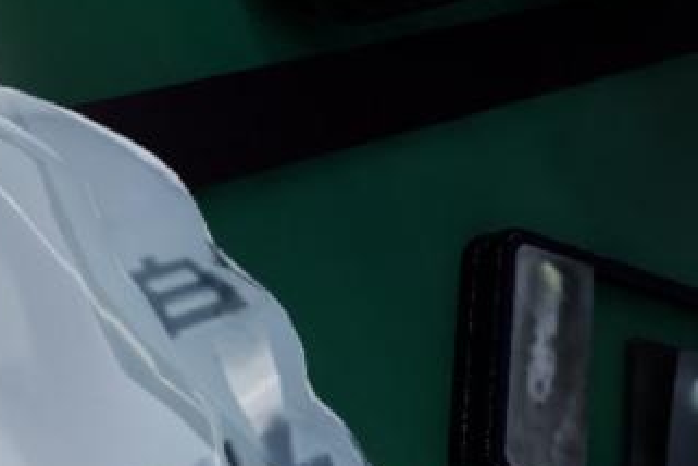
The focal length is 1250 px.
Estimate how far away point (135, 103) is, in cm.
28.1
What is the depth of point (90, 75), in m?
0.285
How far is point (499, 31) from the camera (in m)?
0.351
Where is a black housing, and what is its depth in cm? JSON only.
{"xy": [533, 421], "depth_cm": 32.9}
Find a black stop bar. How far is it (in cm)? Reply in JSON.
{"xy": [381, 83], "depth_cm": 32.3}
